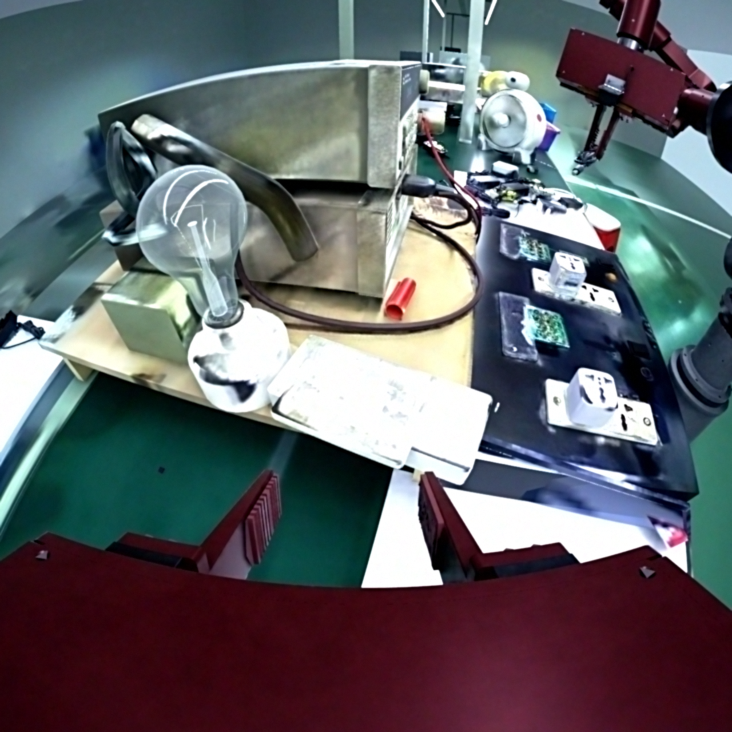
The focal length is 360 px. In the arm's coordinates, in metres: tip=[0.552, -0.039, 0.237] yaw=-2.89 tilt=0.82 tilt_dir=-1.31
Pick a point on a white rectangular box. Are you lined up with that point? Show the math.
White rectangular box: pixel (430, 412)
Going straight down, the gripper lands at: (357, 559)
Gap right in the image: about 0.051 m
Gap up in the image: about 0.078 m
Image right, in the arm's axes = (cos(yaw), sin(yaw)) = (cos(-2.89), sin(-2.89)) = (-0.969, -0.249)
Image up, in the arm's axes = (-sin(yaw), cos(yaw)) = (0.249, -0.969)
Move = gap right * image right + gap up * image up = 0.051 * (-0.969, -0.249) + 0.078 * (0.249, -0.969) = (-0.030, -0.088) m
Target = tip + move = (0.552, -0.039) + (-0.030, -0.088) = (0.522, -0.127) m
Length of the move = sqrt((-0.030)^2 + (-0.088)^2) = 0.093 m
Lined up (within 0.02 m)? 0.093 >= 0.02, so no
